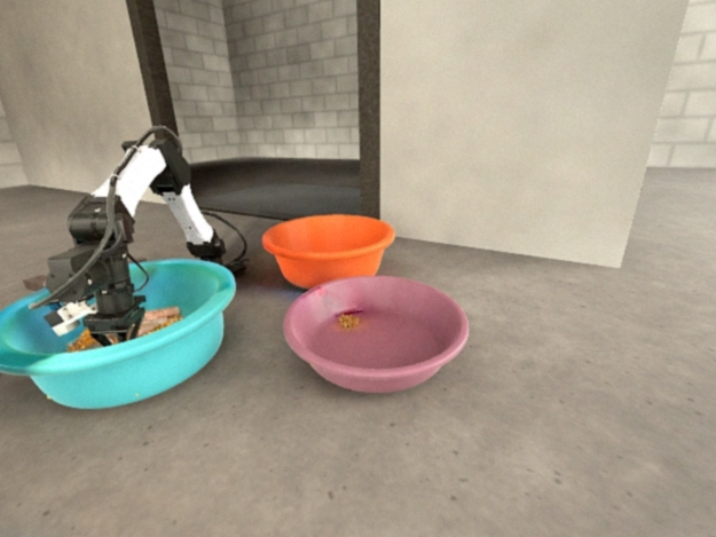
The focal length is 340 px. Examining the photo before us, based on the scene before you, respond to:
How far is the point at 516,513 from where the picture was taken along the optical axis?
44.5cm

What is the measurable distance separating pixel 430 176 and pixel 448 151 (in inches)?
4.34

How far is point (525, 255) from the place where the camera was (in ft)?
3.95

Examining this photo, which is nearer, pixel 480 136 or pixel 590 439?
pixel 590 439

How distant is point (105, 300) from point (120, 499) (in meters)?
0.30

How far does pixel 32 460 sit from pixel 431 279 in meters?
0.92

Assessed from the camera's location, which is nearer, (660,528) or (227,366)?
(660,528)

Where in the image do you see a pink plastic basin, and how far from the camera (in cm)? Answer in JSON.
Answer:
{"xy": [400, 316], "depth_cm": 84.9}

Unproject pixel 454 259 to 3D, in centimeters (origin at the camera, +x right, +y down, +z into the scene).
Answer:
(32.9, -3.6, 118.7)

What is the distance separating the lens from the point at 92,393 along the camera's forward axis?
0.55 meters

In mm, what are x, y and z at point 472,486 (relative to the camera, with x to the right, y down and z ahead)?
(149, 283, 475)

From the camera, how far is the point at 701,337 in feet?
2.51

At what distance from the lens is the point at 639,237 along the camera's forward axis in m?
1.35

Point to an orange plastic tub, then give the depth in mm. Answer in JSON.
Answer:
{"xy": [360, 241], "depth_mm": 1214}

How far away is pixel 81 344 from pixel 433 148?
1161mm

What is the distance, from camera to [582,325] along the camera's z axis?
0.81 metres

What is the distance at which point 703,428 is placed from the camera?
0.56 metres

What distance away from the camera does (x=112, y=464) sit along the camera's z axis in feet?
1.65
